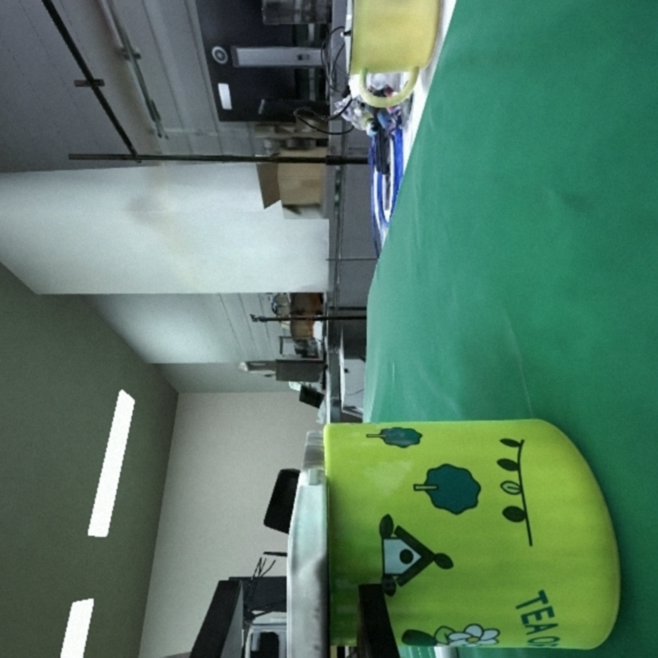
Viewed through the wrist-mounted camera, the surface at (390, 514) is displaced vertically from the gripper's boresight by 2 cm up.
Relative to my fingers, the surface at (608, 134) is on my right.
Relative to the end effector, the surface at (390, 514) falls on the right.
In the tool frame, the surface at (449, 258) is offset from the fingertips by 10 cm right, 14 cm up and 18 cm forward.
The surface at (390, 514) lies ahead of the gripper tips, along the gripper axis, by 2 cm.
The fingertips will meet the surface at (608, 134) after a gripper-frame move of 10 cm right, 15 cm up and 1 cm forward.
